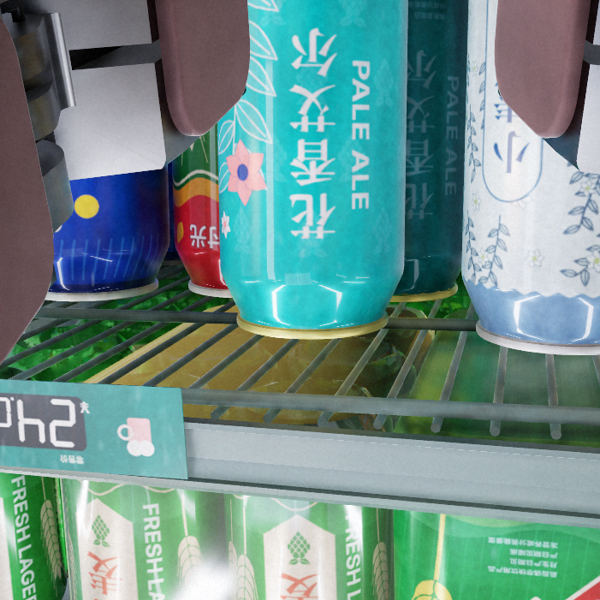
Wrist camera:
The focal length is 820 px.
Operator: The spot at pixel <177, 474> — depth in millimeters?
Robot: 274
Operator: Give me the range from the camera to the spot at pixel <247, 67>. (Unit: millimeters)
Robot: 139
Operator: What's the distance from my viewpoint to the spot at pixel <276, 297> in millimeters?
Robot: 269
Operator: Which one is more distant from the lens: the spot at pixel <106, 405> or the spot at pixel <49, 363>?
Robot: spot at pixel <49, 363>
Operator: At what distance from the camera does the spot at pixel <356, 108> appear in millimeters?
Robot: 255
Operator: Measure the straight-line distance from the spot at pixel <49, 363> to the spot at pixel <177, 474>. (Unit: millimeters)
Robot: 115
Operator: Not the pixel distance, the real one: how far is the spot at pixel <268, 157> from the spot at pixel <247, 67> in millimeters?
Robot: 120
